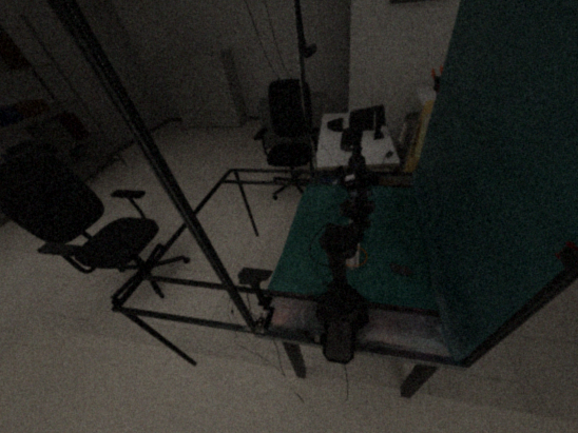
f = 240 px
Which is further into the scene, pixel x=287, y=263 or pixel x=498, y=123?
Pixel x=287, y=263.

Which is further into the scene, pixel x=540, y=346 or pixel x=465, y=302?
Pixel x=540, y=346.

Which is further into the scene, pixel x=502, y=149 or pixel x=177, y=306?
Pixel x=177, y=306.

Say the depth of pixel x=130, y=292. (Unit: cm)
115.7 centimeters.

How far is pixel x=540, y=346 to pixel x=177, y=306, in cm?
253.5 centimeters.

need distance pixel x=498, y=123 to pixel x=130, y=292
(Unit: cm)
155.7 centimeters.

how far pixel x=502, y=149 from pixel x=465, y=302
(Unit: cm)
48.1 centimeters.

